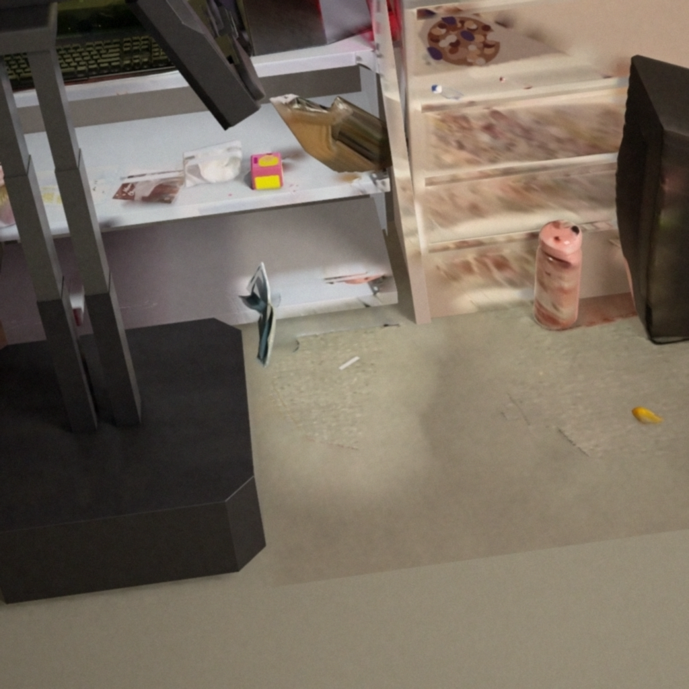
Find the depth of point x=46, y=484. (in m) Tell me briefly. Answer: Depth: 2.76 meters.
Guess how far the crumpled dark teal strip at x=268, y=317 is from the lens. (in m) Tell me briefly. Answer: 3.36 meters, roughly.
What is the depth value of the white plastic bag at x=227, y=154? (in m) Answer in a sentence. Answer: It's 3.25 meters away.
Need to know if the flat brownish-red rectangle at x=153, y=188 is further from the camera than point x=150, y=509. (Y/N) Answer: Y
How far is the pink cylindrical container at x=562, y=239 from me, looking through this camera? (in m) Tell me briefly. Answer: Depth: 3.25 meters.
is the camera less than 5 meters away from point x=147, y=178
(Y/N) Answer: Y
